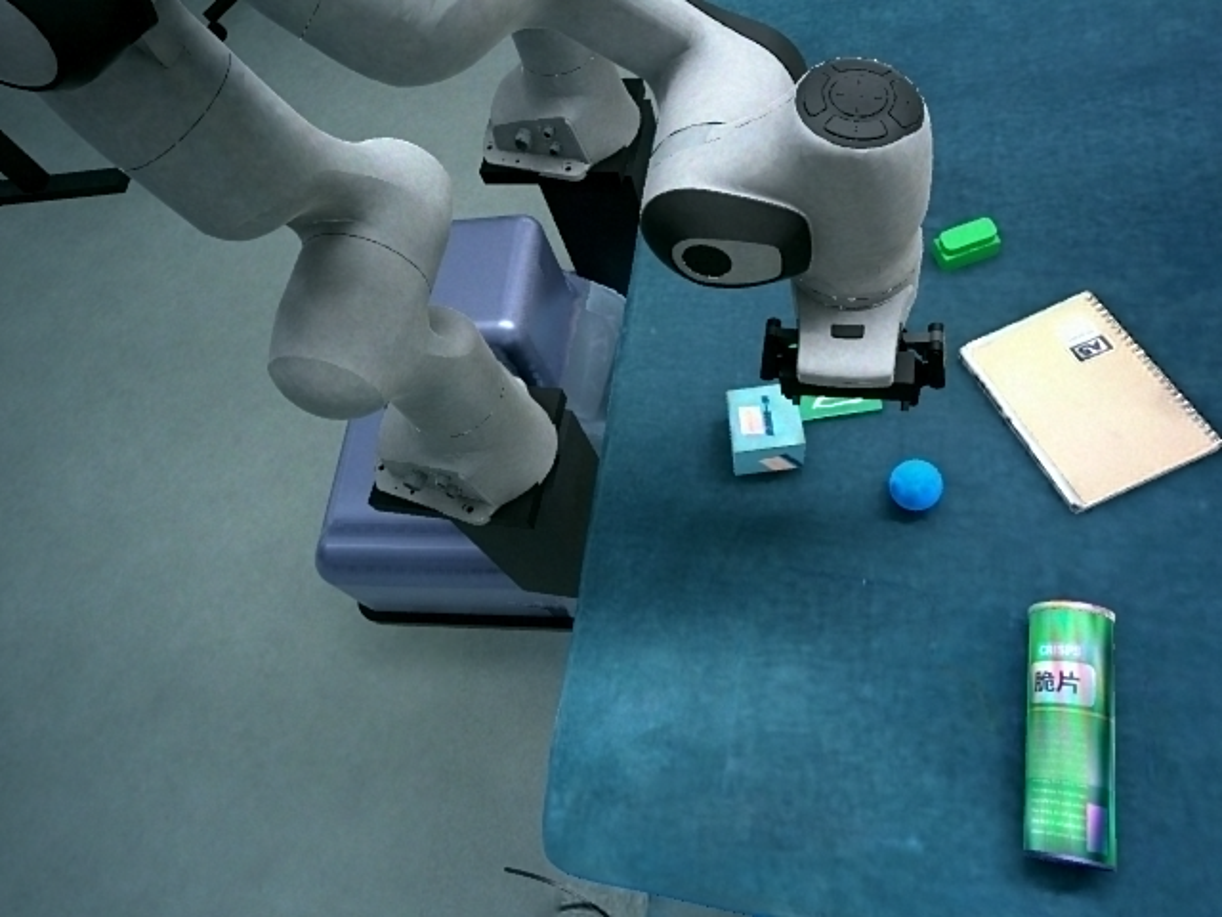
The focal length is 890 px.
**Question:** Estimate the distance between the camera and the cream spiral notebook.
(A) 278 millimeters
(B) 508 millimeters
(C) 929 millimeters
**Answer:** C

**Question:** How far apart are the green chips can at column 1056, row 788 and the light blue box at column 779, row 423 in real space, point to point?
(A) 659 millimeters
(B) 409 millimeters
**Answer:** B

**Question:** How long is the green chips can at column 1056, row 788 at its longest point?
(A) 123 millimeters
(B) 205 millimeters
**Answer:** B

**Question:** I need the width of the blue ball.
(A) 11 millimeters
(B) 23 millimeters
(C) 50 millimeters
**Answer:** C

**Question:** What's the depth of the blue ball in this frame?
(A) 1322 millimeters
(B) 876 millimeters
(C) 1995 millimeters
(D) 580 millimeters
**Answer:** B

